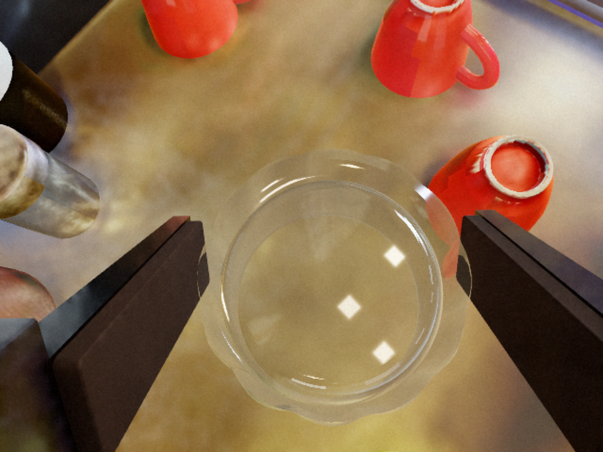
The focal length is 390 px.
How far would the fingers have to move in a straight line to touch the red cup near x=415, y=36?
=> 19.0 cm
lateral delta fingertips to the small shaker near x=77, y=210
=> Left: 14.6 cm
Say the depth of the small shaker near x=77, y=210.
=> 23.4 cm
